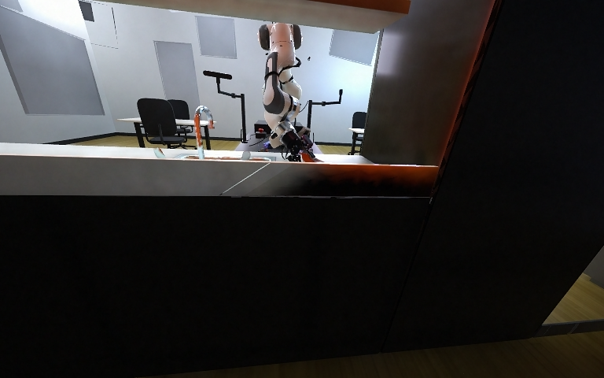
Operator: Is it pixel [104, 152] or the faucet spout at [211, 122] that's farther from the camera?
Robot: pixel [104, 152]
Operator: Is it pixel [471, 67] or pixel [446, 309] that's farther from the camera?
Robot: pixel [446, 309]
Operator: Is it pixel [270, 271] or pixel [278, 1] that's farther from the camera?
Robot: pixel [270, 271]
